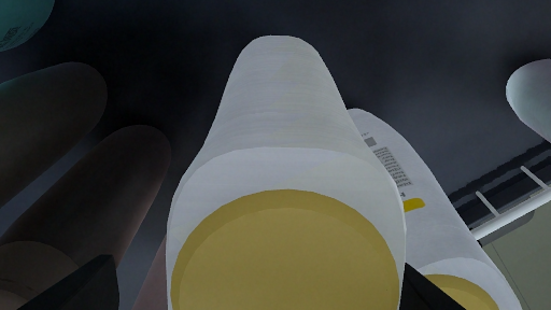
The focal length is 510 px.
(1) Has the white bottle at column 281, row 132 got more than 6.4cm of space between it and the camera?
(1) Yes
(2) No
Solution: 1
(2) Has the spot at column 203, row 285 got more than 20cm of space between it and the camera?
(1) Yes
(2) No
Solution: 2
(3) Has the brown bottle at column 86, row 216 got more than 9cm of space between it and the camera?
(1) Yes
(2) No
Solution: 1
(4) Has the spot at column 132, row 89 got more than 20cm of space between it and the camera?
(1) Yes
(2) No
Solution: 1
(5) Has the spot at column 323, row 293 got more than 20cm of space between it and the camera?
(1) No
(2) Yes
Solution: 1
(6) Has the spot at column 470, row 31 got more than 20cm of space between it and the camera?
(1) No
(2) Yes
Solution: 2
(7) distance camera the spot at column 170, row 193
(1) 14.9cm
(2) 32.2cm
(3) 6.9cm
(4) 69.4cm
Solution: 2
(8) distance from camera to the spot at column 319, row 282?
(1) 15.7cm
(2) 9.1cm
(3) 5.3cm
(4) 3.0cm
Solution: 2
